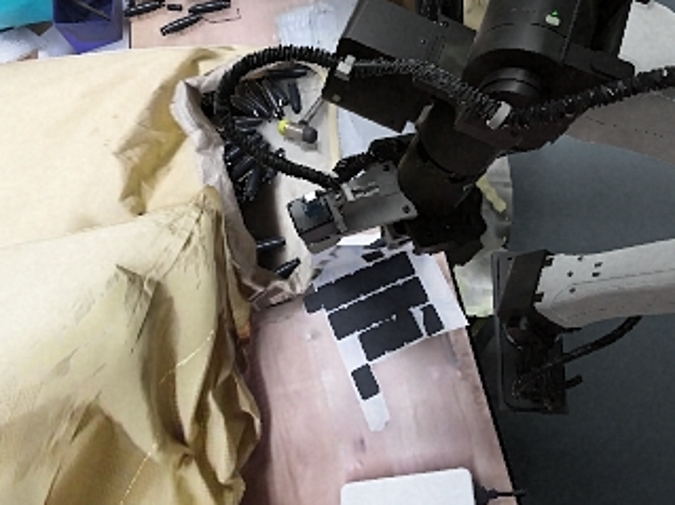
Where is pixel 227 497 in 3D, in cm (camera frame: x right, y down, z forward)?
(-12.1, 27.0, 57.6)

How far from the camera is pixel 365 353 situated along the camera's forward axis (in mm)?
679

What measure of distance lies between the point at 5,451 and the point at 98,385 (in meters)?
0.087

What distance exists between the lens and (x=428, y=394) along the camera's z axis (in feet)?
2.145

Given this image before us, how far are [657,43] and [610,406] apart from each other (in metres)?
1.186

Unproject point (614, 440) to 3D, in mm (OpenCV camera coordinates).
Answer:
(633, 433, 1207)

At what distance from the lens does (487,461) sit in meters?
0.617

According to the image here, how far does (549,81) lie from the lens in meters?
0.260

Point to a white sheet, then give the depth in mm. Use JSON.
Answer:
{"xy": [388, 292], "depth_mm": 707}

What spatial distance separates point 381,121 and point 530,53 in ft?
0.381

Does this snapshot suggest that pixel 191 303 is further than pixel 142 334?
Yes

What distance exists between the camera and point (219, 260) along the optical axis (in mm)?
618

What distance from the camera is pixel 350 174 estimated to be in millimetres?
363

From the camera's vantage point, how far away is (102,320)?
480 millimetres

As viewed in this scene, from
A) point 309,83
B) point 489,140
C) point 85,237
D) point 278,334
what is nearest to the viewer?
point 489,140

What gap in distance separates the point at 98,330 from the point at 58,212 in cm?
25.1

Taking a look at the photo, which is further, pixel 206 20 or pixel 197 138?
pixel 206 20

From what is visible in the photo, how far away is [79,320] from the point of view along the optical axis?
47.0 cm
